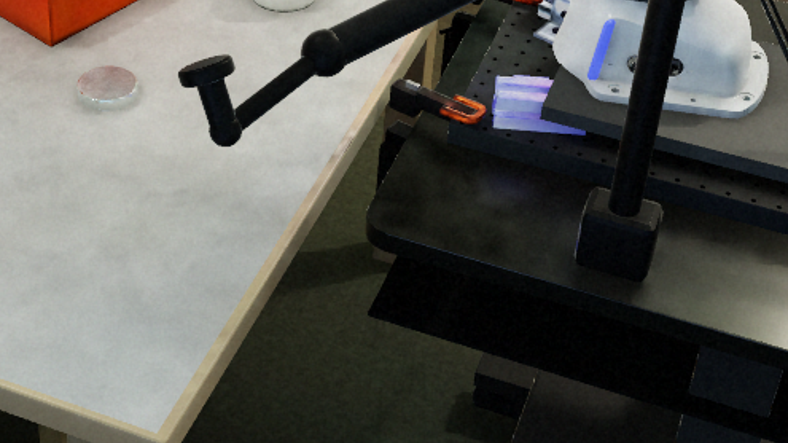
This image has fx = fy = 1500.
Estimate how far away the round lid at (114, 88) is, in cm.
157.5
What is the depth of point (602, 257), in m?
1.412
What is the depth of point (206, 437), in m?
2.176
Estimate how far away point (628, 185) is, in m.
1.368
